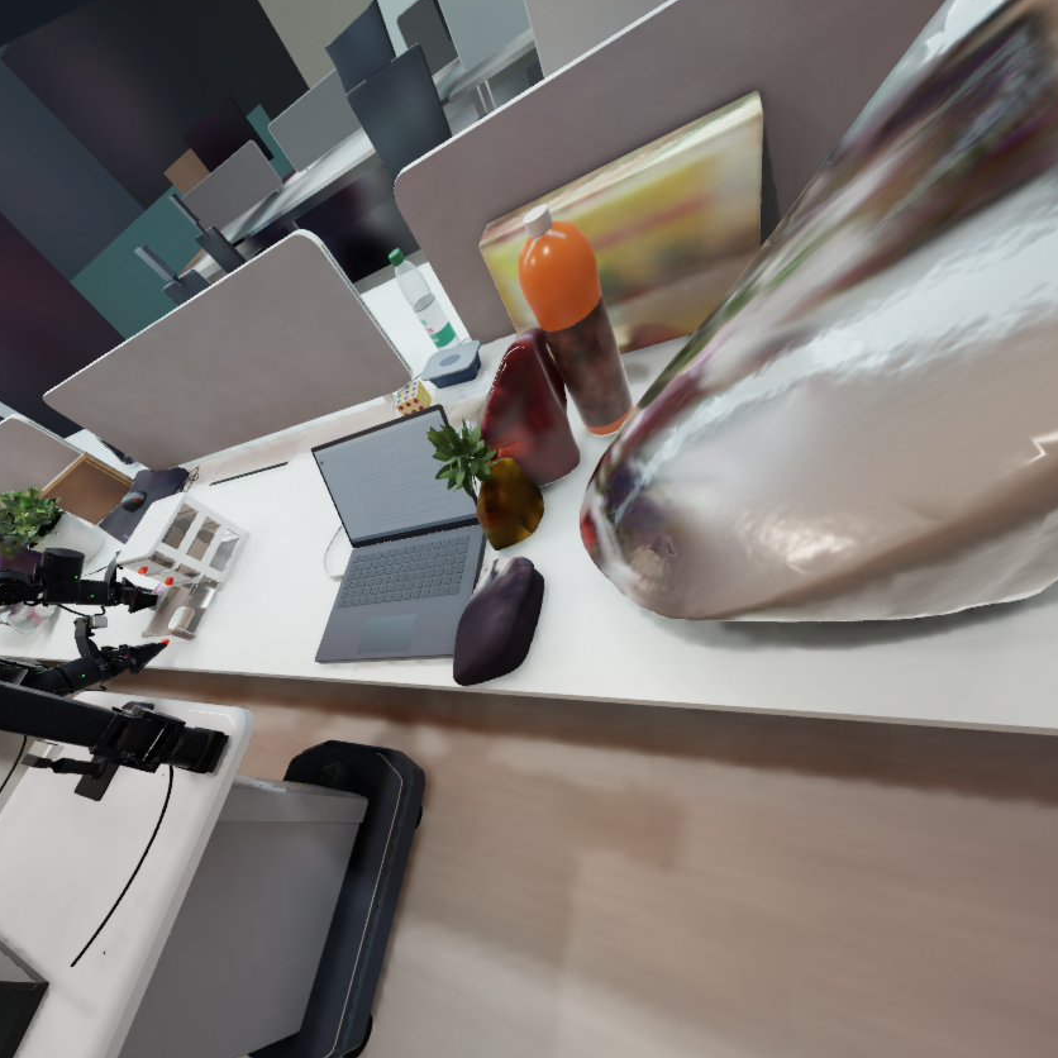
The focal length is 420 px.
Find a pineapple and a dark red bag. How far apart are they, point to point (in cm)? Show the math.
Pineapple: at (506, 494), depth: about 59.8 cm
Dark red bag: at (534, 418), depth: about 59.0 cm
Gap across the image: about 11.1 cm
Depth gap = 59.8 - 59.0 = 0.8 cm
Distance = sqrt(gap across the image^2 + depth gap^2) = sqrt(11.1^2 + 0.8^2) = 11.1 cm
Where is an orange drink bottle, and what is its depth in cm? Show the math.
Location: (575, 292)
Edges: (541, 328), (607, 311)
Apparent size = sqrt((607 - 541)^2 + (328 - 311)^2) = 68 px
True size: about 8.6 cm
Depth = focal length * true size / apparent size = 420 * 8.6 / 68 = 53.1 cm
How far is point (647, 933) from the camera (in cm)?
96.8
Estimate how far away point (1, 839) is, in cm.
88.9
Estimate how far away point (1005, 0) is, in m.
0.32
